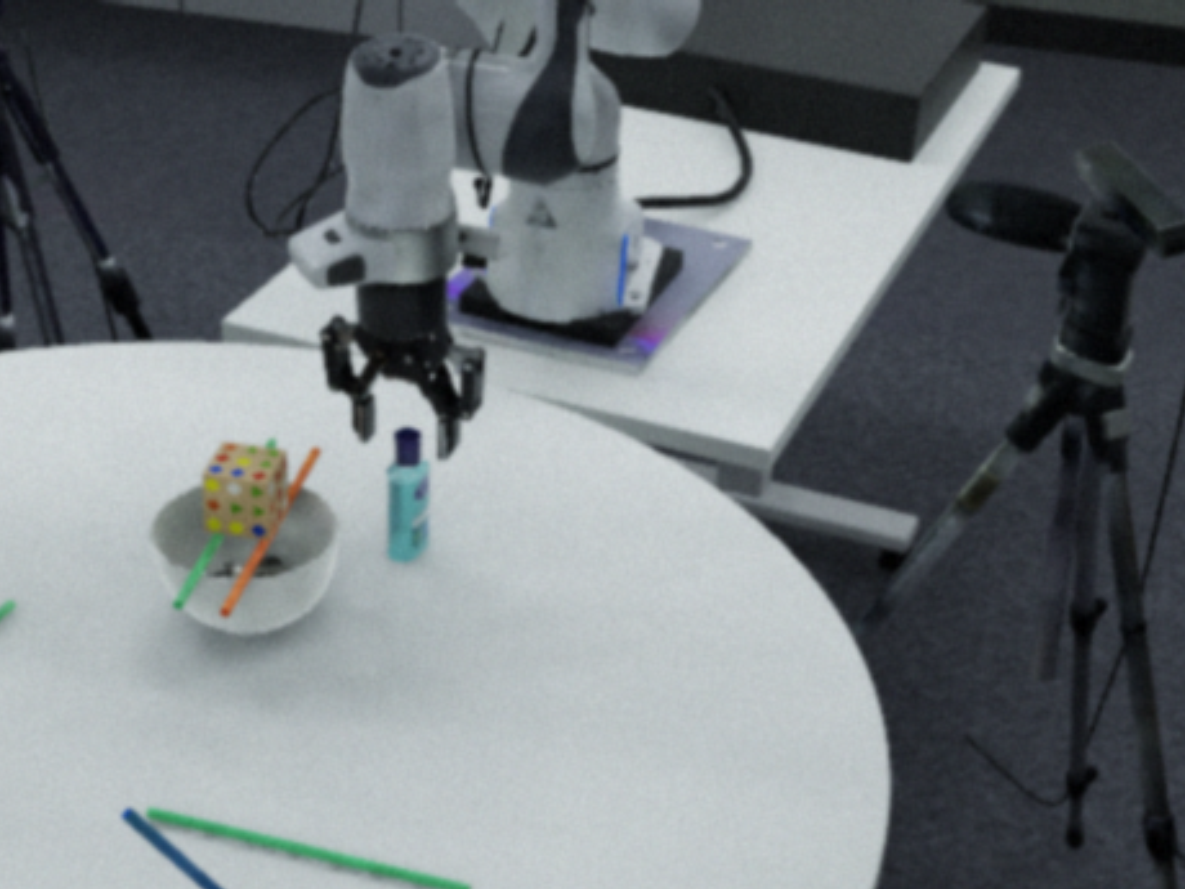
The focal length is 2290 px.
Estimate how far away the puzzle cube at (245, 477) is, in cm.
185.7
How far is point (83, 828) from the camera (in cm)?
165.6
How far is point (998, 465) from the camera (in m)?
2.083
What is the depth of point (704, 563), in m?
2.003
